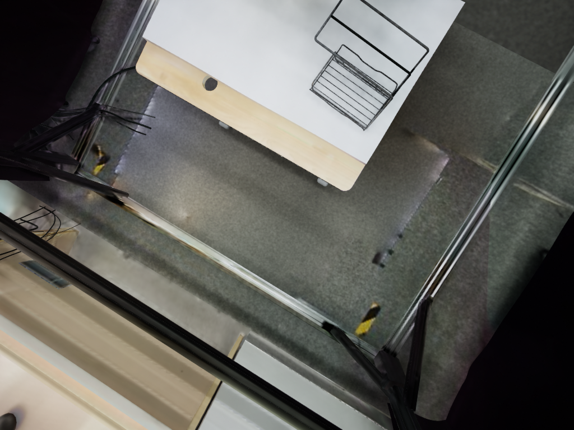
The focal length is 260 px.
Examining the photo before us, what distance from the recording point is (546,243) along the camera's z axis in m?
1.280

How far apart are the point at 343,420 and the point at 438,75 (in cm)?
172.6

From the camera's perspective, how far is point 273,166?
1.414 meters

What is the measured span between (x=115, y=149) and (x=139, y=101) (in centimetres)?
31.4

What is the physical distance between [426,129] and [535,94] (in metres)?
0.510

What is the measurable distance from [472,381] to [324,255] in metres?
0.952

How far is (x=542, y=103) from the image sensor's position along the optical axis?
3.973ft

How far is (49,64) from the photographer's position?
1323 mm

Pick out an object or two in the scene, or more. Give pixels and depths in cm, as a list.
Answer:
- wire rack [340, 57]: 50.3 cm

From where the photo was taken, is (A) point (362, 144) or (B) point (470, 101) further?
(B) point (470, 101)

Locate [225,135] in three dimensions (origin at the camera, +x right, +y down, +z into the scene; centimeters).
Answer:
(-33.7, -43.5, 143.4)

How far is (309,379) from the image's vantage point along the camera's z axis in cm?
137.3

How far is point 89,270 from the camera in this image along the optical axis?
803 mm

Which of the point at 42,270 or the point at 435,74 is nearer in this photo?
the point at 42,270

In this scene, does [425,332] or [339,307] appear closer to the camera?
[425,332]

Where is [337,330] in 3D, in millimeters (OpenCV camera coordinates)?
(264, 608, 1374)

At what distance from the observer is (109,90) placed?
1.459 metres

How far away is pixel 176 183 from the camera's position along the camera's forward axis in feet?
4.872
